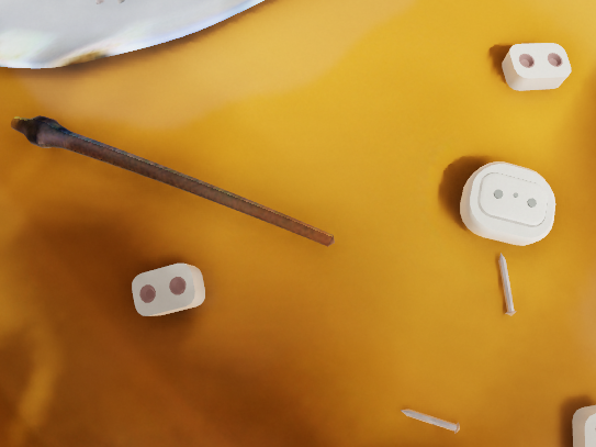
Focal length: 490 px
What's the range from the camera to point 547,77? Answer in cm.

11.4 centimetres

Estimate the distance from the camera to point 518,42. Answer in cm.

12.6 centimetres

Checking: how far is point 382,87 from my camera right now? Answer in cm.

12.8 centimetres

Between point 8,426 and point 547,77, what's the distance? Answer in cm.

18.6 centimetres

Check whether the distance from the camera to point 54,63 is below 30 centimetres.

Yes

depth of point 80,65
Answer in cm.

14.3 centimetres

Estimate how far from the lens point 290,230 is. Answer in cm.

12.0 centimetres

